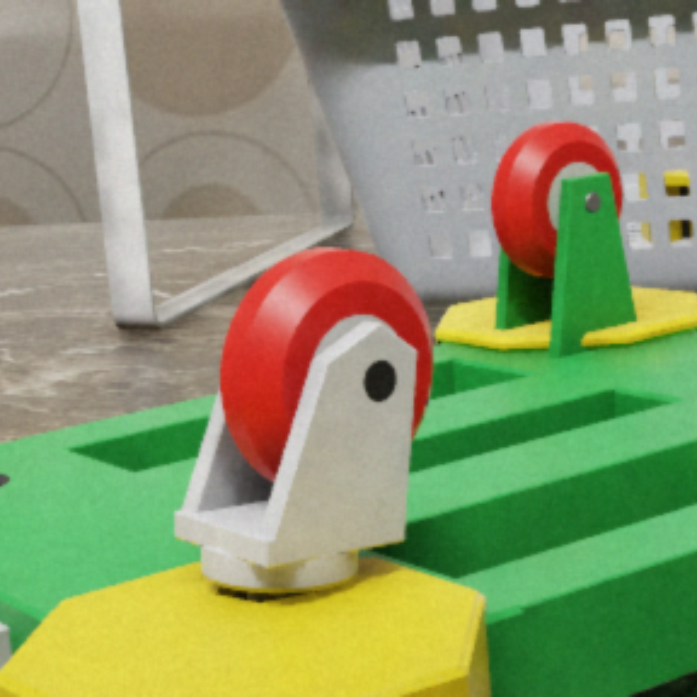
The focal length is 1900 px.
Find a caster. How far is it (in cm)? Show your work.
Position in the image: (310, 415)
Endpoints: (215, 399), (408, 455)
Span in the image = √((408 - 215)² + (455 - 399)²) = 201 px
Actual span ≈ 2.4 cm
Distance = focal length · actual span / span in the image = 1900 · 2.4 / 201 = 22.7 cm
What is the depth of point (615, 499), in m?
0.281
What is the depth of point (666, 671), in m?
0.236
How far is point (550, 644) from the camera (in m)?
0.225
